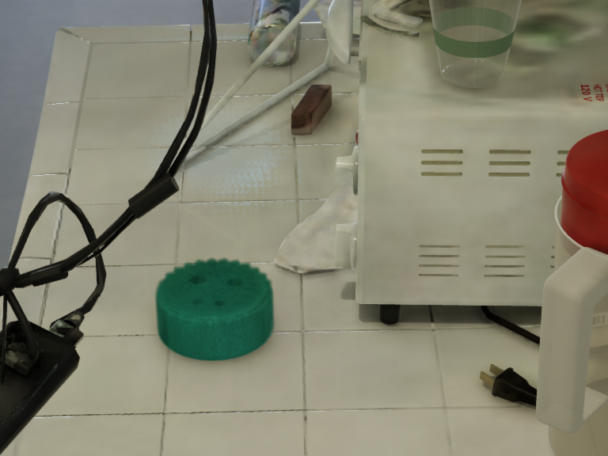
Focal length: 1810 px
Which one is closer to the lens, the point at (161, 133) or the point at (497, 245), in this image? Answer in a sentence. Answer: Pretty sure it's the point at (497, 245).
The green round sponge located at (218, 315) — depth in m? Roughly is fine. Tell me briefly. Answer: 1.5 metres, roughly.
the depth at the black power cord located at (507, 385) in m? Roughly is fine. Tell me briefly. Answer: Maybe 1.4 metres.
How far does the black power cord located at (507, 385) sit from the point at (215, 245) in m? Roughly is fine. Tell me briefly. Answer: About 0.3 metres, straight-line.
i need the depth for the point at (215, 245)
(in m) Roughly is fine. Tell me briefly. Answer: 1.7 metres from the camera.
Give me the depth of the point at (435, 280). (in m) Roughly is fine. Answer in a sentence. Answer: Its depth is about 1.5 metres.
